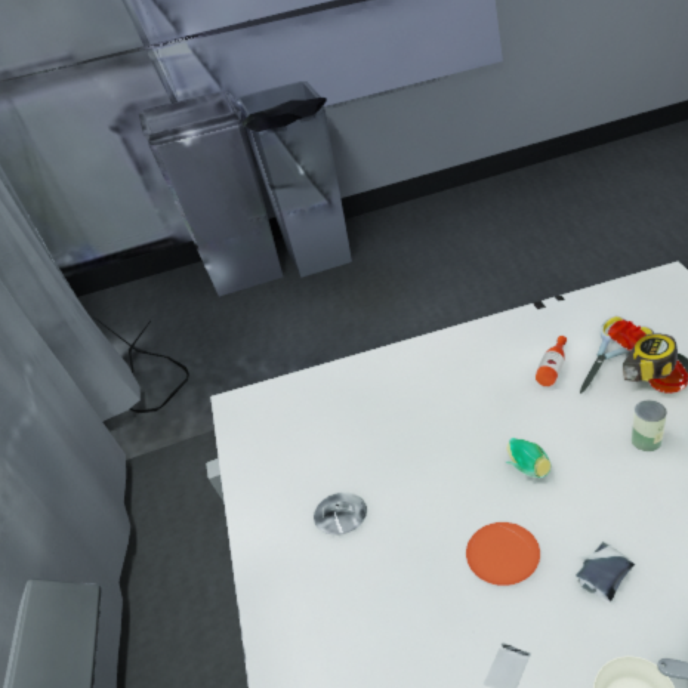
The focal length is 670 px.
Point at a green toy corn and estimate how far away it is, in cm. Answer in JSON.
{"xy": [527, 453], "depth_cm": 92.4}
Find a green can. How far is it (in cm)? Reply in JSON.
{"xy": [647, 431], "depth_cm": 93.2}
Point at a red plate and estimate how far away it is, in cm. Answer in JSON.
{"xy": [517, 561], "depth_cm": 84.7}
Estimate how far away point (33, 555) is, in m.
1.339
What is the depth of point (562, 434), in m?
1.002
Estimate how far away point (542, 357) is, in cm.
113.2
